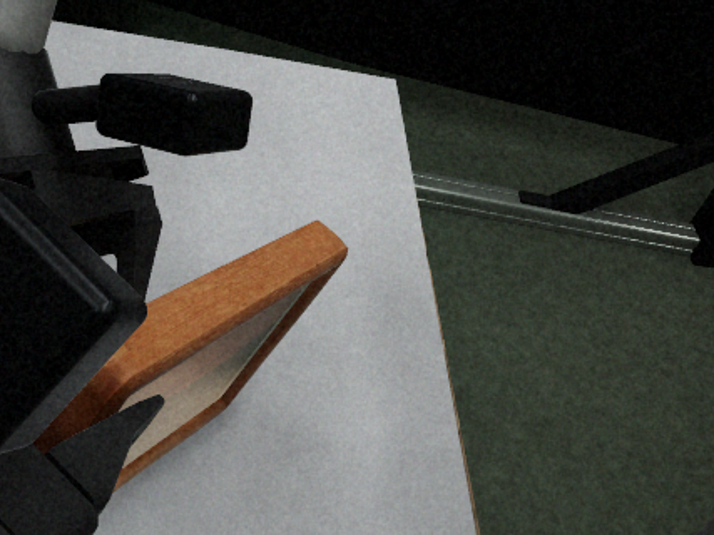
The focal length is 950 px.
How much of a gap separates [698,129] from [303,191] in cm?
134.5

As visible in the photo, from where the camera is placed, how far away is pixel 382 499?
1.537 feet

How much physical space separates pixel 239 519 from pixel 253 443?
4.2 centimetres

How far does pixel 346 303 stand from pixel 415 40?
1169 mm

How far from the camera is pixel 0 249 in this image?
0.608 ft

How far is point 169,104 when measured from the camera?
12.92 inches

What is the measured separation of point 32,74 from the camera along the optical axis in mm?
375

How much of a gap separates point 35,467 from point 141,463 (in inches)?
6.79

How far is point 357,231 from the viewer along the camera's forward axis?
1.959ft

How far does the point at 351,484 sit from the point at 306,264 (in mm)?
135

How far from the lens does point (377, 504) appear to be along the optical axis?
0.466 meters

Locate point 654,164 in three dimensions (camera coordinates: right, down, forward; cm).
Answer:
(49.6, -17.1, 157.2)

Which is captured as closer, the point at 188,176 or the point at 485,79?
the point at 188,176

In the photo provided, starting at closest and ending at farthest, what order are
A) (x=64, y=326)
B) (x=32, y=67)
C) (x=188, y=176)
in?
(x=64, y=326) → (x=32, y=67) → (x=188, y=176)

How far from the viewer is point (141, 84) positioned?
0.333 metres

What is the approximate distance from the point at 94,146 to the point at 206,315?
0.299 meters

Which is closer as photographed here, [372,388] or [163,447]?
[163,447]

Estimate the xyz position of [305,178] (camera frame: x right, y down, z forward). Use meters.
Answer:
(-0.034, -0.058, 0.620)

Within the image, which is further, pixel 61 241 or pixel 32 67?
pixel 32 67

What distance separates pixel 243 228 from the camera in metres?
0.574

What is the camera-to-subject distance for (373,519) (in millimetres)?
460

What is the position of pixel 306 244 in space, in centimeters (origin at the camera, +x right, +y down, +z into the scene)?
(-2.1, -1.0, 40.2)

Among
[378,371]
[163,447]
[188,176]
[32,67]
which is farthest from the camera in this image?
[188,176]
